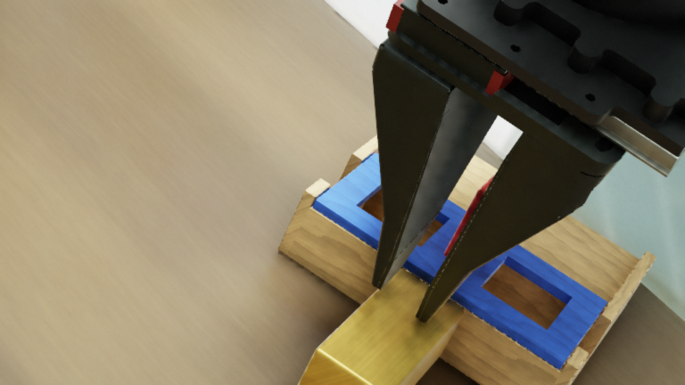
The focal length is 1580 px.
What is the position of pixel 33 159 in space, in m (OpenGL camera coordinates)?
(-0.087, 0.009, -0.445)

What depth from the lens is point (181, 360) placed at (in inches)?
15.79

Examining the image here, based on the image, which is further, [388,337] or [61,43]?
[61,43]

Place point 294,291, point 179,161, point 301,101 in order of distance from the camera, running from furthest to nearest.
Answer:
point 301,101 → point 179,161 → point 294,291

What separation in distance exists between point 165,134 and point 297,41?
95mm

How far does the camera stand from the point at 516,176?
1.209ft

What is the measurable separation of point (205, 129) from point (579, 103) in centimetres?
17.4

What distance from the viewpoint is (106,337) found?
1.303ft

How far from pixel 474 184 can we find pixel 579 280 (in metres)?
0.046

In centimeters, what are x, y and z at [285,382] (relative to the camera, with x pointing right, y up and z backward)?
(-1.5, -4.9, -41.0)

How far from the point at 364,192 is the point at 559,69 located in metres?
0.115

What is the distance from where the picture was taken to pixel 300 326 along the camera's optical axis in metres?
0.431

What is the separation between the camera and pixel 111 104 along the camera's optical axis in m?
0.482

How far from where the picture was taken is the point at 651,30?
359 mm

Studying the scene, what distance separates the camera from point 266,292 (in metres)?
0.437

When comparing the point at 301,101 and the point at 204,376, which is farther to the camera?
the point at 301,101

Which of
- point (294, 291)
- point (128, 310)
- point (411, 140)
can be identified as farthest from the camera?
point (294, 291)

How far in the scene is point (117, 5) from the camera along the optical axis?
0.531 metres

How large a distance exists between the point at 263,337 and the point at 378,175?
7.0 centimetres

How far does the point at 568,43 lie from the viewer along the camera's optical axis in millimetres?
357

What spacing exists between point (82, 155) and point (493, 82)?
147 mm

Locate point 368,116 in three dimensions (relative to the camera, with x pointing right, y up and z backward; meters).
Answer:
(0.009, 0.026, -0.537)

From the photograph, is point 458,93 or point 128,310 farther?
point 128,310
